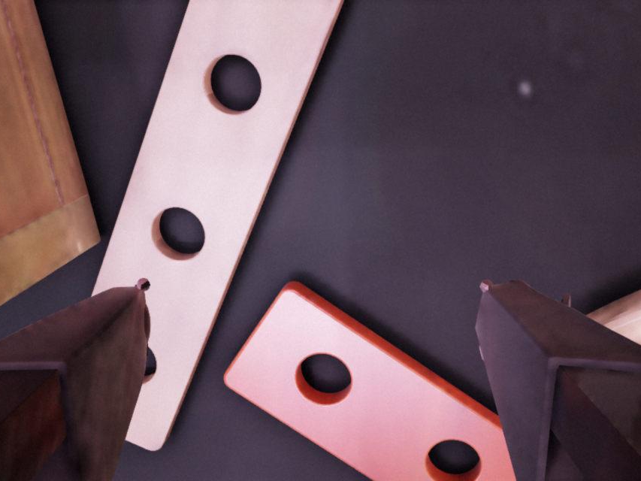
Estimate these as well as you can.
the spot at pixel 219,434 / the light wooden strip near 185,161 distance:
71 mm
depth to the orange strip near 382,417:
188 mm
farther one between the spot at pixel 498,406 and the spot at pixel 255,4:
the spot at pixel 255,4
